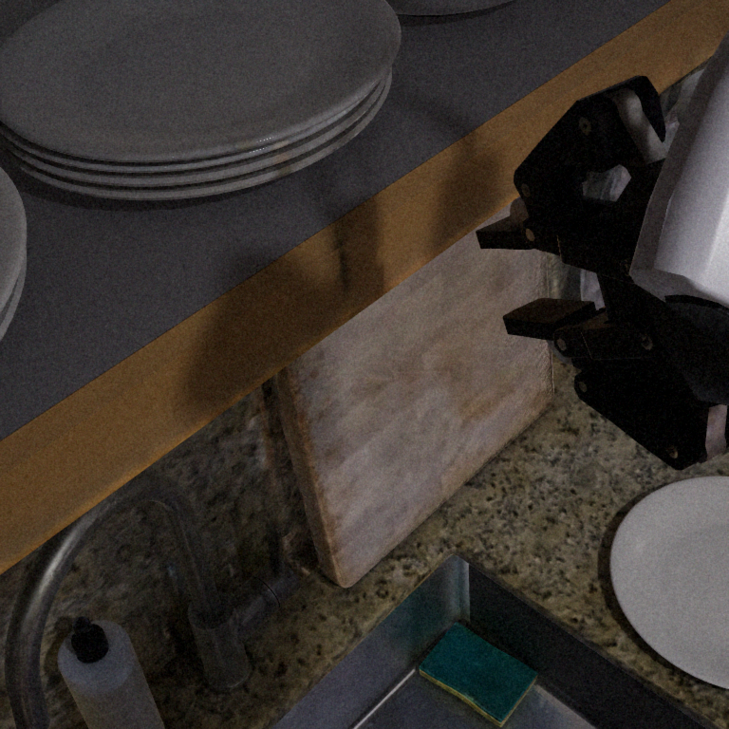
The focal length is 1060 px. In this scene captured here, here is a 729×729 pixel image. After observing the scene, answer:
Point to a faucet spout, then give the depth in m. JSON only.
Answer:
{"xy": [21, 664], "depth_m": 0.744}

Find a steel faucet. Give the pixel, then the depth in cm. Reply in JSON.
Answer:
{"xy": [233, 627], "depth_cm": 100.0}

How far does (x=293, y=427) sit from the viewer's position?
3.225ft

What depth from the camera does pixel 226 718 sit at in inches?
40.61

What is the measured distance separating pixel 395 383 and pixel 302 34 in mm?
516

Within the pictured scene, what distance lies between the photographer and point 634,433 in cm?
38.5

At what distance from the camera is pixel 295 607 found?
111.8 cm

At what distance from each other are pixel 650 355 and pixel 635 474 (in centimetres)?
90.6

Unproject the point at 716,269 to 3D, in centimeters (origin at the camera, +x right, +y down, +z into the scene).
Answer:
(7.3, -2.0, 22.0)

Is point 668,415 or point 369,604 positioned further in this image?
point 369,604

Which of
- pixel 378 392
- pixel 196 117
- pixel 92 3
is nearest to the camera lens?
pixel 196 117

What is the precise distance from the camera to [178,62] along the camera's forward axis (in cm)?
56.8

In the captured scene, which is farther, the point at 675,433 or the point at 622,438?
the point at 622,438

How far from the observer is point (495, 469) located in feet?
4.062

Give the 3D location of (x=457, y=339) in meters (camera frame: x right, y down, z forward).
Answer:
(0.097, -0.026, 1.102)

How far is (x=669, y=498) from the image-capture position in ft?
3.816

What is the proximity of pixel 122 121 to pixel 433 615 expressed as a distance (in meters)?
0.823

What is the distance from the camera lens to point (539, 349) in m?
1.229

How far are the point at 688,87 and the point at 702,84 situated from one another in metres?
1.136
